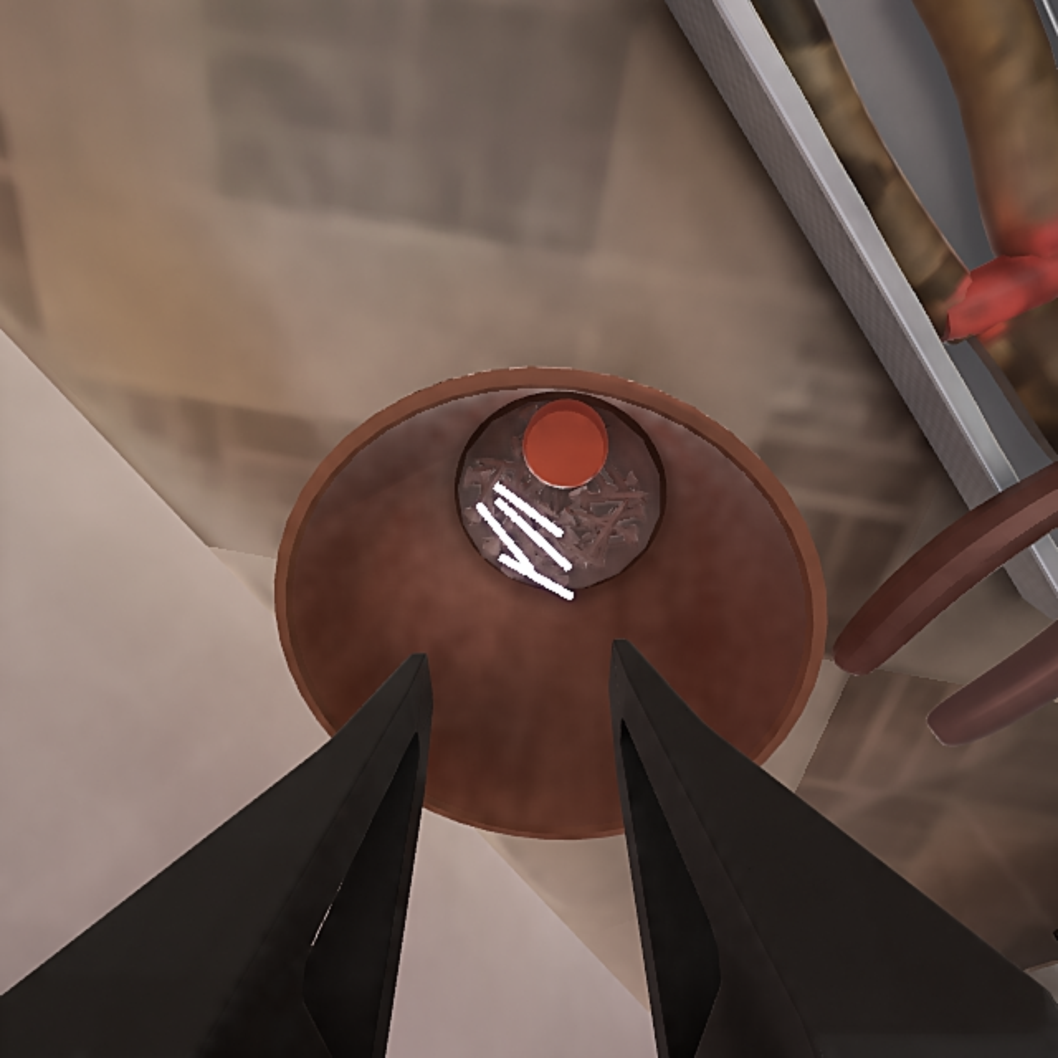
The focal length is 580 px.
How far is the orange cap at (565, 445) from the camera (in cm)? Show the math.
Actual size ≈ 2.9 cm
Opposite edges: (565, 400), (565, 487)
Size in pixels = 487 - 400 = 87 px
Depth = focal length × actual size / size in pixels = 580 × 2.9 / 87 = 19.3 cm
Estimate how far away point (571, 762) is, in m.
0.17
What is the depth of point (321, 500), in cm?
12.6
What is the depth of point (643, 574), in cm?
22.2
